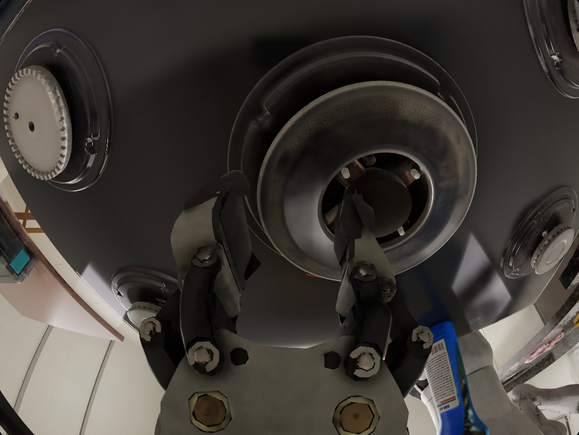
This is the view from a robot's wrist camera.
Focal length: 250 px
Not the pixel distance, the real one: how far is the large burner ring seen at (x=288, y=166) from point (x=118, y=286)?
1) 12 centimetres 2) 26 centimetres
Answer:
2) 26 centimetres
Give me the depth of point (x=450, y=259).
1) 10 centimetres 2) 22 centimetres
Answer:
2) 22 centimetres
Tell me if the large burner ring seen at (x=288, y=166) is beyond 7.3 centimetres from the camera.
1) Yes 2) No
Answer:
1) Yes
How far is the small grey burner cap seen at (x=558, y=244) from me, looking through this camera?
1) 4 centimetres 2) 35 centimetres 3) 8 centimetres 4) 16 centimetres
Answer:
4) 16 centimetres
which one closer to camera, point (x=341, y=133) or point (x=561, y=220)?
1) point (x=341, y=133) 2) point (x=561, y=220)
Answer:
1) point (x=341, y=133)
For my depth test, please say which of point (x=118, y=286) and point (x=267, y=363) is the farther object.
1) point (x=267, y=363) 2) point (x=118, y=286)
Answer:
2) point (x=118, y=286)
